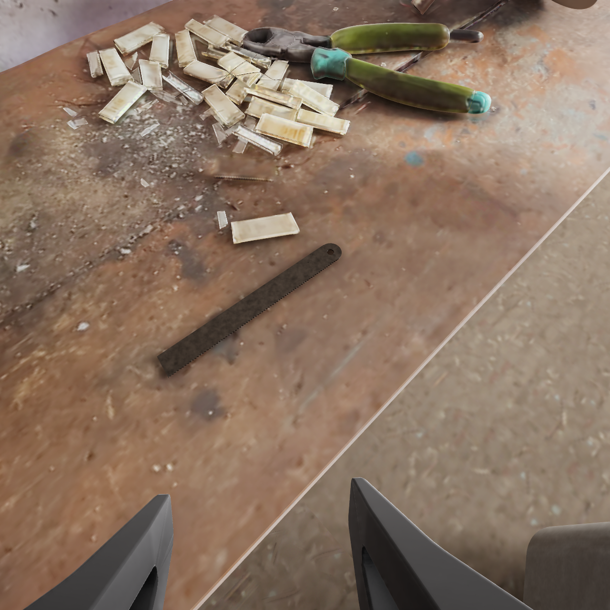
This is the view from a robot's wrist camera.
TCP correction for the slot insulator at x=112, y=57 - left: 11 cm; up: 15 cm
left or right from the jaws to the green handled pliers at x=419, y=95 - right
forward distance from the fingertips along the gripper's axis to the point at x=215, y=112 - 24 cm
the point at x=85, y=365 distance from fingertips - 14 cm
tool tip to the green handled pliers along axis - 24 cm
claw alignment to the point at x=215, y=112 - left: 3 cm; up: 11 cm
hand-cam up/down offset from the tool axis to the green handled pliers - up: 12 cm
